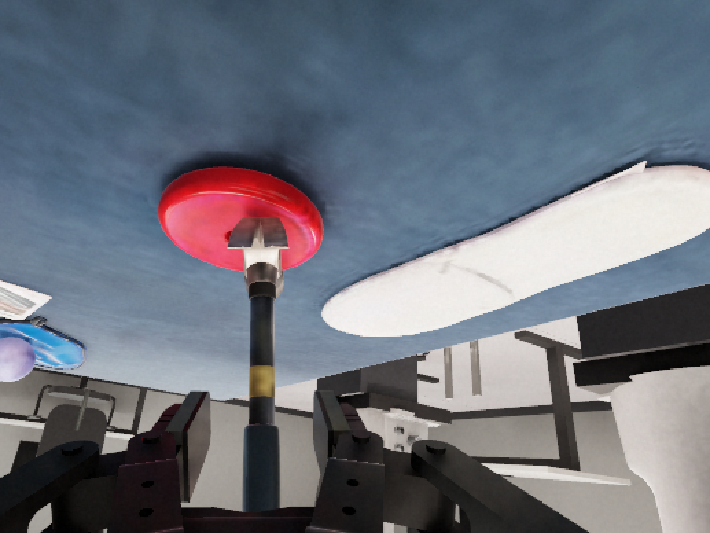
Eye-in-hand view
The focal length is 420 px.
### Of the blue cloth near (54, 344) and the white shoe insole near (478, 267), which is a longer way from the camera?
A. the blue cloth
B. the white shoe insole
A

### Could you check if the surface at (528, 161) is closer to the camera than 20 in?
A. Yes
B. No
A

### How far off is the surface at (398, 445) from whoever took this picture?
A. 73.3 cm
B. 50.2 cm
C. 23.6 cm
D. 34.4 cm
A

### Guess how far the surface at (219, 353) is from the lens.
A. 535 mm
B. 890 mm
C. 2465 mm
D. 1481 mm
A

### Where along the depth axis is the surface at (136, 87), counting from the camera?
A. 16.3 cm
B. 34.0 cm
A

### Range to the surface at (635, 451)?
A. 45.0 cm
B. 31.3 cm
A

